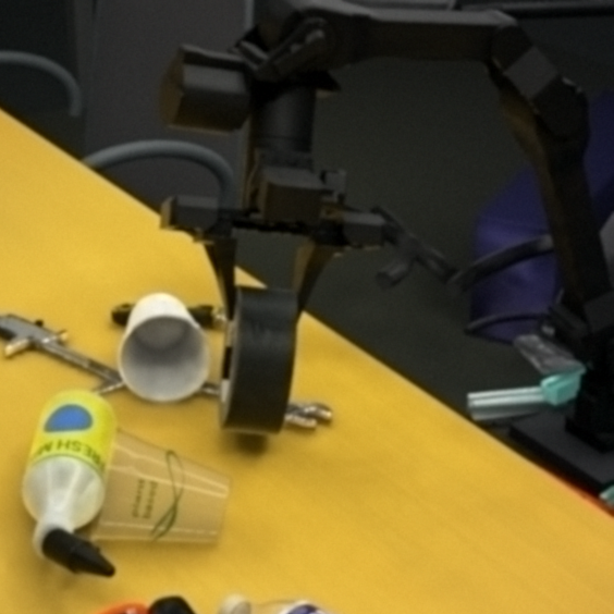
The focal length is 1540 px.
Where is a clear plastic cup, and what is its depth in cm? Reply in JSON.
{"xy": [184, 499], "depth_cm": 117.5}
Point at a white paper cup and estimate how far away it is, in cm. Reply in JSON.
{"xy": [166, 344], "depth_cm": 150.6}
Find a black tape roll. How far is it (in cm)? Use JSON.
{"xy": [261, 351], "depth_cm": 126.1}
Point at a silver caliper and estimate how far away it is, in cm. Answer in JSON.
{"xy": [19, 336], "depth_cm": 151.4}
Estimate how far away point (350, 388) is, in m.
1.443
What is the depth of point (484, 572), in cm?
117.5
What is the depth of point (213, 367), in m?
1.481
